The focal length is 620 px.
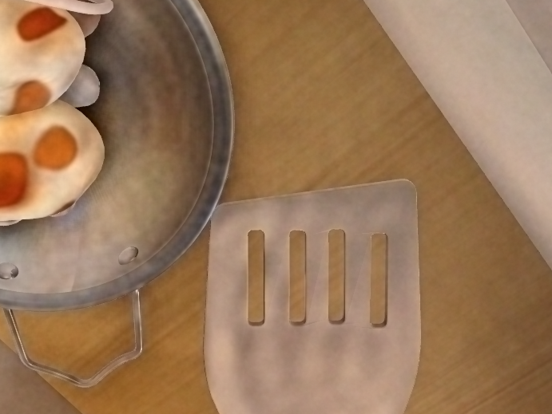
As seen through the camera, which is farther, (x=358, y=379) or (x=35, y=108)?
(x=35, y=108)

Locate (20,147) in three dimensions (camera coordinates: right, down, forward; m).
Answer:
(-0.057, -0.013, 0.135)

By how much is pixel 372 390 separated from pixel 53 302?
0.089 metres

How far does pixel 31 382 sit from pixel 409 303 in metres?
0.135

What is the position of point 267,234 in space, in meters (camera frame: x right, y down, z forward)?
(-0.001, 0.005, 0.103)

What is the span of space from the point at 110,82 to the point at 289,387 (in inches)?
4.00

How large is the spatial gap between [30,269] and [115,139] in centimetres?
4.2

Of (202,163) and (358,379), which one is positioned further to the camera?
(202,163)

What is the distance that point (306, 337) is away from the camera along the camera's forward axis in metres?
0.102

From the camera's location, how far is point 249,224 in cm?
10.3

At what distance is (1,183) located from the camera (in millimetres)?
136

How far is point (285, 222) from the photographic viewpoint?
0.341ft

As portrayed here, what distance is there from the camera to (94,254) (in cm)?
16.6

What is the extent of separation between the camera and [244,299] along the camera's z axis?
0.333ft

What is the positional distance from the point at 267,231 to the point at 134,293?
6.6 cm

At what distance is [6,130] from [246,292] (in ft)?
0.231

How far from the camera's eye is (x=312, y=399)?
0.332 feet

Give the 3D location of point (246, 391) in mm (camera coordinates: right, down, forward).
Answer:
(-5, 30, 100)

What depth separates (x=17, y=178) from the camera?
13.7cm

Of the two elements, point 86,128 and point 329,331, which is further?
point 86,128

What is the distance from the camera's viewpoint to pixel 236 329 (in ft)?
0.330
